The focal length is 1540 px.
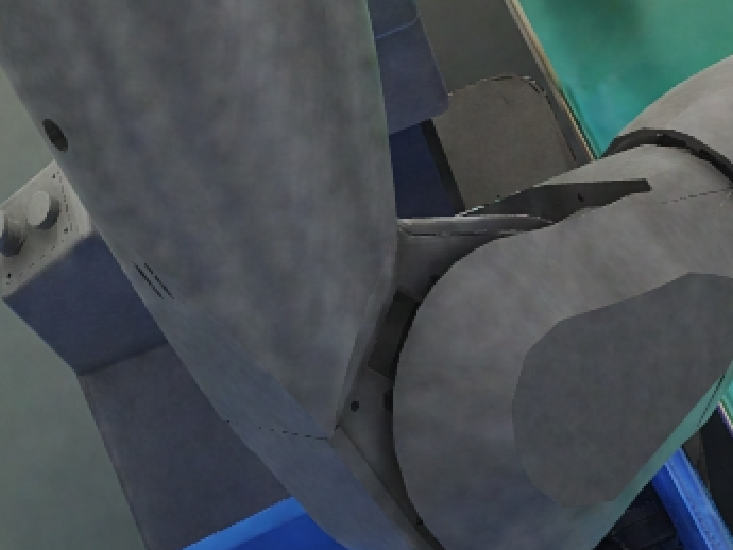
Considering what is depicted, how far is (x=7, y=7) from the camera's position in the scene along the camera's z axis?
0.410m

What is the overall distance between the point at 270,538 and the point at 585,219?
0.607 metres

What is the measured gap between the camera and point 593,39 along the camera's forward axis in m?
1.027

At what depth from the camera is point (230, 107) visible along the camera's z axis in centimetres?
40.8

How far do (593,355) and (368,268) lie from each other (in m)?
0.077

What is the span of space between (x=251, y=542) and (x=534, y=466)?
62.0 cm

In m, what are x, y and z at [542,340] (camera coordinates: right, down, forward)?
(0.052, 0.019, 0.455)

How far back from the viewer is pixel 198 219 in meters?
0.421

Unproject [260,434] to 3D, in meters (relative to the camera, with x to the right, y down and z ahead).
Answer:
(-0.033, 0.050, 0.483)

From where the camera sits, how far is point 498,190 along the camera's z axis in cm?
158.8

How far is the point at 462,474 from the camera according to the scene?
454 mm

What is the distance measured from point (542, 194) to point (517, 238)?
0.288ft

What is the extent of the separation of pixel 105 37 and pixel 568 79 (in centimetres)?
65.2

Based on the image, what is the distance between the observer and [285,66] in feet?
1.351

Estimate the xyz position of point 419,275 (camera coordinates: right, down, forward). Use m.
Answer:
(0.016, 0.000, 0.467)

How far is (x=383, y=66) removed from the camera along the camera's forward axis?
1.036m

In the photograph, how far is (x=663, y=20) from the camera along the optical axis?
40.17 inches
